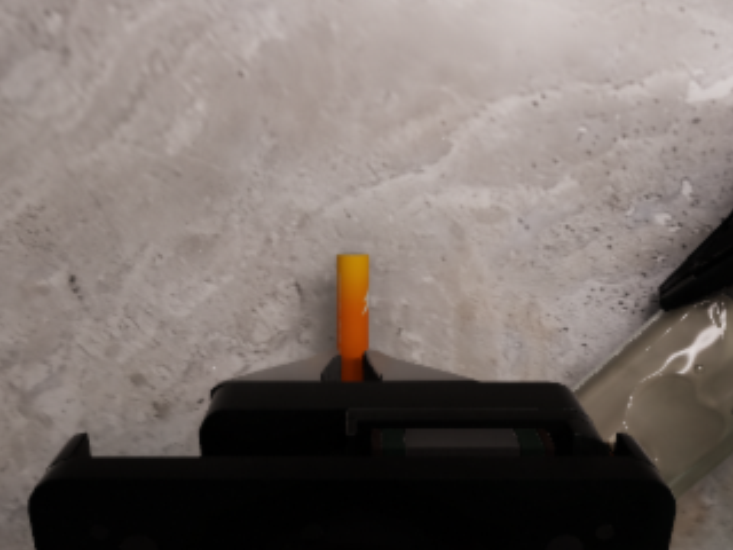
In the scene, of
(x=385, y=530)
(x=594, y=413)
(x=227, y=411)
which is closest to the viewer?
(x=385, y=530)

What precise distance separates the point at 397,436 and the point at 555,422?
0.091ft

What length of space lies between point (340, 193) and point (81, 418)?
12.1 cm

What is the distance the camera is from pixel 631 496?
101 millimetres

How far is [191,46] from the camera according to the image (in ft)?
0.720

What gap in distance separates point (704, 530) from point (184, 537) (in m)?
0.205

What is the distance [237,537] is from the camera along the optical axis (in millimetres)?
101

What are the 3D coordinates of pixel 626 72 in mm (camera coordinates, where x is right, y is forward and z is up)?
(88, 222, 69)

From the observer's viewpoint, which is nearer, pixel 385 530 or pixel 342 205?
pixel 385 530

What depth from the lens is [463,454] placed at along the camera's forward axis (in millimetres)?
108

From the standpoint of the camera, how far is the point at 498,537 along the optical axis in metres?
0.103

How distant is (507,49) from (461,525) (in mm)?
169

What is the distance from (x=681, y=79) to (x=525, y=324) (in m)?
0.098

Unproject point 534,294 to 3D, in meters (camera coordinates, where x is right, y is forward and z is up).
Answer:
(0.058, 0.227, -0.007)

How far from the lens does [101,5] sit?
21.8 centimetres

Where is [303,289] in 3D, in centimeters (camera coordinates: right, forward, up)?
(-2.2, 22.6, -0.5)

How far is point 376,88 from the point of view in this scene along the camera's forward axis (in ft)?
0.726

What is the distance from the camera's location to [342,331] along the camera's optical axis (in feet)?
0.653

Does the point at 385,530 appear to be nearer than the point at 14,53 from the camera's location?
Yes

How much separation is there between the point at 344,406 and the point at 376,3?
0.508 feet

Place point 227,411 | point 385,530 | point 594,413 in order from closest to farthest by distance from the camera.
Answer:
point 385,530 < point 227,411 < point 594,413

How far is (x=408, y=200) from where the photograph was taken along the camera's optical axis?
0.224m

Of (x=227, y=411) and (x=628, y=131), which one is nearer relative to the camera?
(x=227, y=411)
